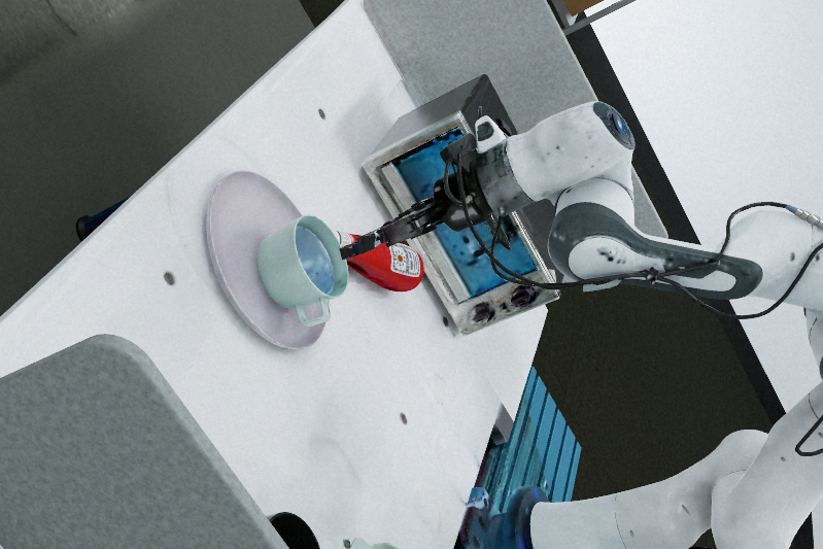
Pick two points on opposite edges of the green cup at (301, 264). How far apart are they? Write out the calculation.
Physical span ≈ 13.8 cm
Edge pixels: (280, 228), (330, 313)
Span in pixels = sqrt((330 - 280)^2 + (313 - 228)^2) = 99 px
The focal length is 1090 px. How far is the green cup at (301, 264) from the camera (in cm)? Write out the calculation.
Depth = focal length * physical span / span in pixels = 1090 * 13.8 / 99 = 151.9 cm
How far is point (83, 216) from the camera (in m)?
2.16
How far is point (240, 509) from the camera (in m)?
0.85
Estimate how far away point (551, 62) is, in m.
2.09
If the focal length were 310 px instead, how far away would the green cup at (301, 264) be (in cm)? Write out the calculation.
Depth = focal length * physical span / span in pixels = 310 * 13.8 / 99 = 43.2 cm
